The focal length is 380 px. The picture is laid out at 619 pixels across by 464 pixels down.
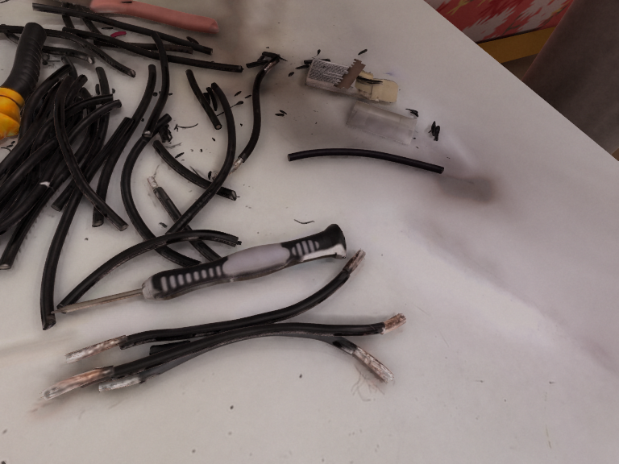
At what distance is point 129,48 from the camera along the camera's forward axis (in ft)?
0.915

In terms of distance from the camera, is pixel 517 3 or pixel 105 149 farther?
pixel 517 3

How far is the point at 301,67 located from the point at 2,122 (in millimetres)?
200

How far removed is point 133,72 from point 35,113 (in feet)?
0.229

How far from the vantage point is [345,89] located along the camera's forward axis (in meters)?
0.282

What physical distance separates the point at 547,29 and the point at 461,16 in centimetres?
47.9

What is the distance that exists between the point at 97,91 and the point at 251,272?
0.179 m

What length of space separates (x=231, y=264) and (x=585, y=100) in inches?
21.58

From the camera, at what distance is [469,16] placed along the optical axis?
1.004m

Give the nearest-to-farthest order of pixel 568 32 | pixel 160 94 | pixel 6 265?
pixel 6 265 < pixel 160 94 < pixel 568 32

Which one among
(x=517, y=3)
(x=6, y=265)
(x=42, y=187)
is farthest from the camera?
(x=517, y=3)

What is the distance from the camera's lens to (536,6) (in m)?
1.103

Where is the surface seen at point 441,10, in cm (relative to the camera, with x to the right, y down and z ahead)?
(32.9, -55.3, 93.8)

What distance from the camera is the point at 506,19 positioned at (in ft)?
3.572

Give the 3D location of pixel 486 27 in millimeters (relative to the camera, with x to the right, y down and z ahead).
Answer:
(507, -585, 1075)

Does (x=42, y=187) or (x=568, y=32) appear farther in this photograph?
(x=568, y=32)

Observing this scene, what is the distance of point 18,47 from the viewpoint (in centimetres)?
24.7

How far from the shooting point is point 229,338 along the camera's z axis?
167 millimetres

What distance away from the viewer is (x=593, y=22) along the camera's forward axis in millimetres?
457

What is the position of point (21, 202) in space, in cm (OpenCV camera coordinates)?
(-15.0, -1.5, 19.5)

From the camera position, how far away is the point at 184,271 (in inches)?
7.02

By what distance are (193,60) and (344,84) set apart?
0.114 meters

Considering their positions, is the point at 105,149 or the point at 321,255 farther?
the point at 105,149
